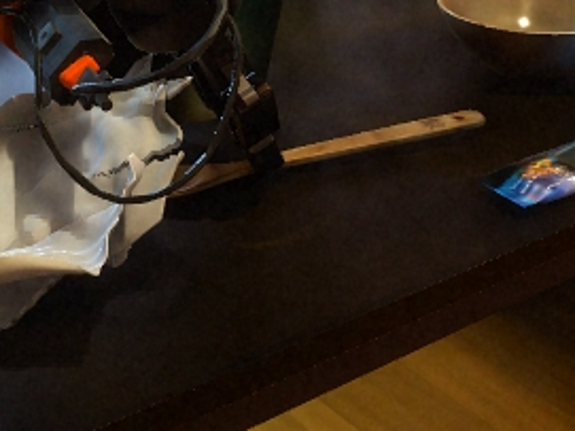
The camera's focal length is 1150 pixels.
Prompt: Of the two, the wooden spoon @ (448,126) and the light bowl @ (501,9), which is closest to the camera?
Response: wooden spoon

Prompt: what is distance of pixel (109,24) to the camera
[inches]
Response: 33.0

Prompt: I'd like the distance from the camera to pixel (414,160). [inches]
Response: 33.0

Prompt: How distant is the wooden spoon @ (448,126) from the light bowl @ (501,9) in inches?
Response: 9.5

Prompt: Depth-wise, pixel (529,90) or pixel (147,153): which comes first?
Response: pixel (147,153)

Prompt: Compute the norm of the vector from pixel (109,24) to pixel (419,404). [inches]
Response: 44.2

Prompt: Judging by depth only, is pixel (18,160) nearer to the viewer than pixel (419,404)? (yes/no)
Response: Yes.

